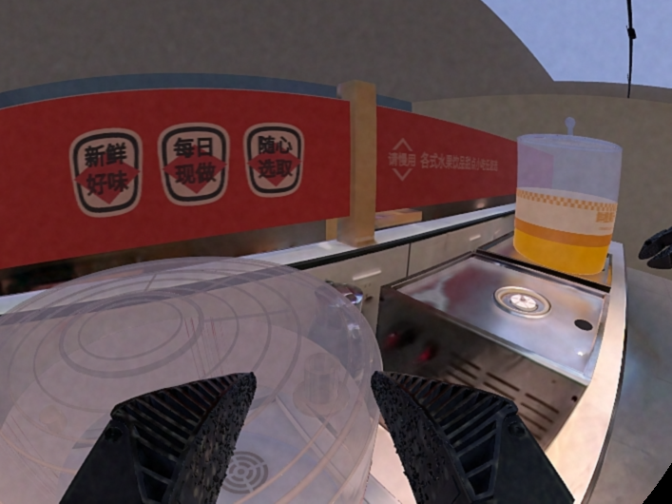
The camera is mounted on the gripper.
fingertips to the spot at (446,369) along approach axis: 228 millimeters
the spot at (452,292) sideways correction: right 248 millimeters
jaw tip to the spot at (413,337) distance: 380 millimeters
the spot at (446,369) left or right of hand: right
fingertips to the spot at (452,292) along approach axis: 336 millimeters
wrist-cam vertical offset from the gripper axis to the spot at (446,369): down 210 millimeters
